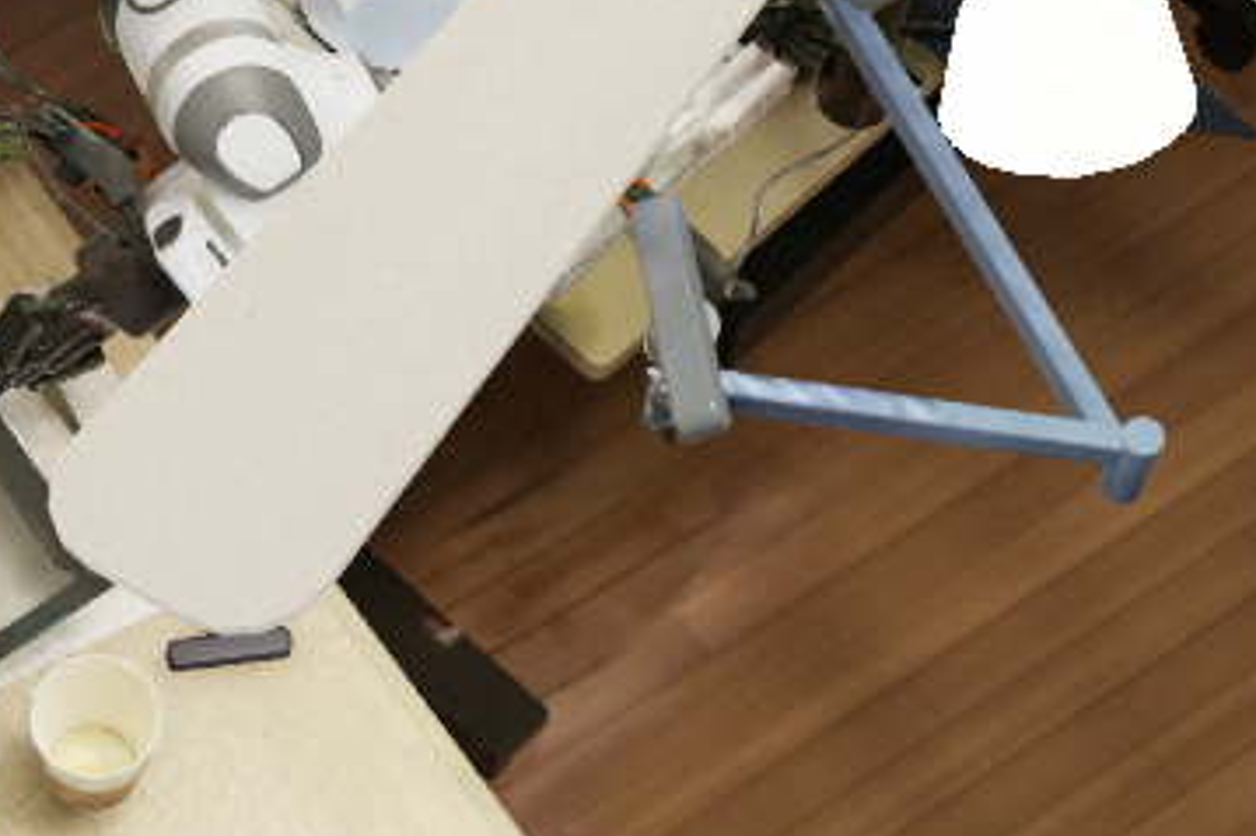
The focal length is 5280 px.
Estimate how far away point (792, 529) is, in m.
4.714
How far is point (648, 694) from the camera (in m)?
4.640
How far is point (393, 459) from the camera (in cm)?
210.6
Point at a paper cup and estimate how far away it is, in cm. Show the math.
Pixel: (71, 729)
Edge pixels: (28, 698), (149, 758)
Span in pixels = sqrt((149 - 28)**2 + (758 - 698)**2) = 135 px
Real span ~ 9.1 cm
Depth = focal length * real span / span in pixels = 5280 * 9.1 / 135 = 355.9 cm
